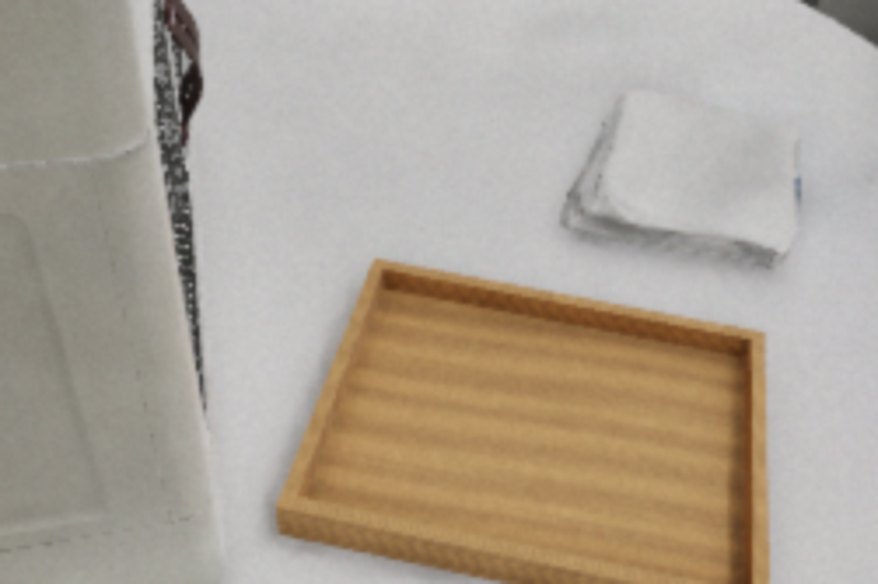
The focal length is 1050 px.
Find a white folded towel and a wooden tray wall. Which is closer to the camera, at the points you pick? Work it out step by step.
White folded towel: pixel (701, 155), depth: about 75.9 cm
Wooden tray wall: pixel (466, 295), depth: about 64.0 cm
Compare the depths: 64.0 < 75.9
Answer: wooden tray wall
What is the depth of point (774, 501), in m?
0.565
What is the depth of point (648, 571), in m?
0.500
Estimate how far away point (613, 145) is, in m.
0.763
